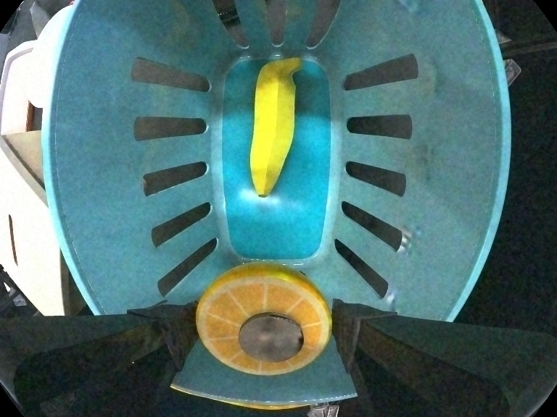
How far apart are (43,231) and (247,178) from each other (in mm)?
163

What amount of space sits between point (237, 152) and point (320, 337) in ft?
0.492

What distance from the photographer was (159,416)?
0.255 meters

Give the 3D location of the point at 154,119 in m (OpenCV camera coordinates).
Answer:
(-0.112, -0.081, 0.172)

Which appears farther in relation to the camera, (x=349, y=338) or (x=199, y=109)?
(x=199, y=109)

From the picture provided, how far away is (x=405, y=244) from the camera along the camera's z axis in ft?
0.371

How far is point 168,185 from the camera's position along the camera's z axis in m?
0.192

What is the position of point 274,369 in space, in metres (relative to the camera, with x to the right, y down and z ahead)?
(-0.002, 0.067, 0.077)

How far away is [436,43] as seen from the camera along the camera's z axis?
65 mm

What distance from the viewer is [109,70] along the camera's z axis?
70 mm

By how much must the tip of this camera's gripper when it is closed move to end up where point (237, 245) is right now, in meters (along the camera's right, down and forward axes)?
(-0.032, -0.007, 0.120)

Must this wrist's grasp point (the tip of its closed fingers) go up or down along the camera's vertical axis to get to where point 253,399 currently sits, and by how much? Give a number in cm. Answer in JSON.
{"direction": "down", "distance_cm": 7.1}

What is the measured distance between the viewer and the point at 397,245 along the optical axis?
0.685 ft

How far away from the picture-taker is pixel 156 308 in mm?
63

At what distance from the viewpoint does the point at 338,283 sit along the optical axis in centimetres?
17.5

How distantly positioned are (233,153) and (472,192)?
0.543ft

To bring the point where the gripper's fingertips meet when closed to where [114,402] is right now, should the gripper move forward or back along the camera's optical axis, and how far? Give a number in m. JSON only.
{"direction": "back", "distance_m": 0.052}

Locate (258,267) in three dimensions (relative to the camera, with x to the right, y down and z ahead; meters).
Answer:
(-0.007, 0.020, 0.075)

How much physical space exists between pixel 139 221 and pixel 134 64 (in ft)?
0.527

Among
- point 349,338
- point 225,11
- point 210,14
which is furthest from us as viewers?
point 225,11

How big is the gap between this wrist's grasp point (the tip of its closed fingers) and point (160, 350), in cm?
4.4

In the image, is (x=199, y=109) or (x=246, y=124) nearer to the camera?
(x=199, y=109)

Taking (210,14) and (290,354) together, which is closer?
(290,354)

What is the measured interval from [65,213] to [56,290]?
10.5cm

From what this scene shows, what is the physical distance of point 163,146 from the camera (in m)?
0.123

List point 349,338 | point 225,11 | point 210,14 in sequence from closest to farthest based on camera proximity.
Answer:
point 349,338 → point 210,14 → point 225,11

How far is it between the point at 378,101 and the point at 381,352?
0.434 ft
